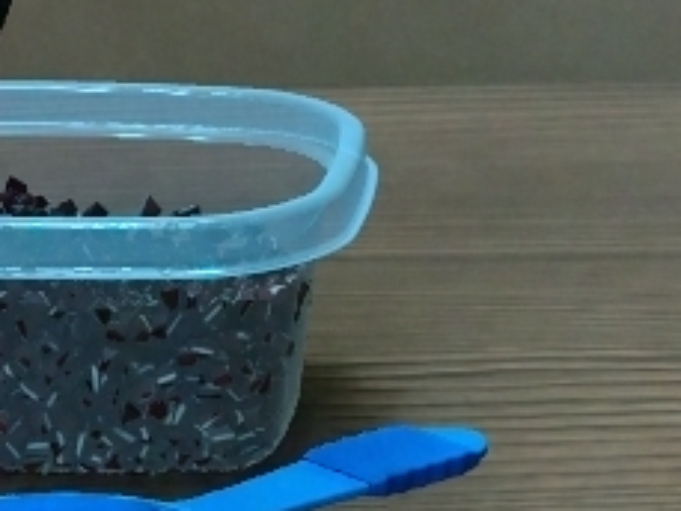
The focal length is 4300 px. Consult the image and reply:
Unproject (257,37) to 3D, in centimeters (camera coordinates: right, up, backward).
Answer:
(-2.7, 7.1, -140.0)

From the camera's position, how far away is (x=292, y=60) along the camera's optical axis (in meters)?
1.40

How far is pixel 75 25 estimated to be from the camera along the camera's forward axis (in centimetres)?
139.9

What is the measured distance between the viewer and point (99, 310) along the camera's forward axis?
105.8 centimetres

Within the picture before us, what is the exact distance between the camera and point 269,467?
3.576ft

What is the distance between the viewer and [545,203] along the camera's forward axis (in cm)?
128.5

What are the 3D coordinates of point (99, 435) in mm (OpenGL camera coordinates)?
(-60, -45, -1075)

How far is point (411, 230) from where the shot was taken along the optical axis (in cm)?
126.3

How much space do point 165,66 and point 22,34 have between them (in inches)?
1.87

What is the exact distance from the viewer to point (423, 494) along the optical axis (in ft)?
3.52

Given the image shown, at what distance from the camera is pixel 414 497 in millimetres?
1070
